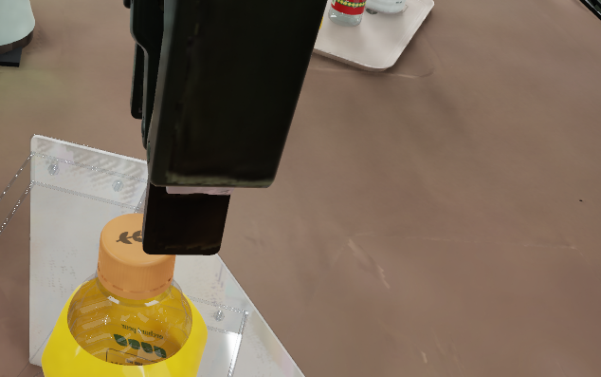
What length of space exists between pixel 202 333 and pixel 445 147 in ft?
2.305

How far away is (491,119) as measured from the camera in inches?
42.30

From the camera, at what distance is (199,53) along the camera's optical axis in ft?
0.477

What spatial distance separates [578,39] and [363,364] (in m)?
0.842

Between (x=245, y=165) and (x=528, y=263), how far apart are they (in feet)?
2.381

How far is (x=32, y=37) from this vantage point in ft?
3.299

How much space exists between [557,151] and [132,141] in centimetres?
52.7

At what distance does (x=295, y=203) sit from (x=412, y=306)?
16.4 cm

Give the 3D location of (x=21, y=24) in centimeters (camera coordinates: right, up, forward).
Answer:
(-35.0, 20.6, 96.2)

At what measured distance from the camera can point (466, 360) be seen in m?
0.725

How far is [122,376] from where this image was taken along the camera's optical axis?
0.303 meters

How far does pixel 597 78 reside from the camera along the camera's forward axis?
1.233 meters

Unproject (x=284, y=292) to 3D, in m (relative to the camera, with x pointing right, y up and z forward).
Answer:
(-0.016, -0.095, 0.740)

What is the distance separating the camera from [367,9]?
4.177 feet

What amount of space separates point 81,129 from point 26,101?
0.083 metres

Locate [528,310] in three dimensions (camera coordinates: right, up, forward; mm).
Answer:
(210, -113, 795)

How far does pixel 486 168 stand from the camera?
0.977 m

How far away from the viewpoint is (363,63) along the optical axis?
1125 millimetres
